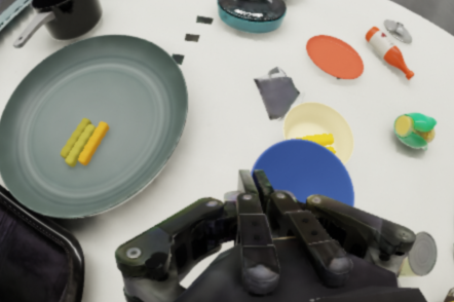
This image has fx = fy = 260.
At what distance from the camera does the black baking pan seen at (x=13, y=258) appear? Report lengths in mm.
222

Left or right: where is the large grey plate seen at (x=39, y=178) relative to the jaws?
left

Give me the fingertip distance to the black saucepan seen at (x=71, y=7). Report lengths in mm.
362

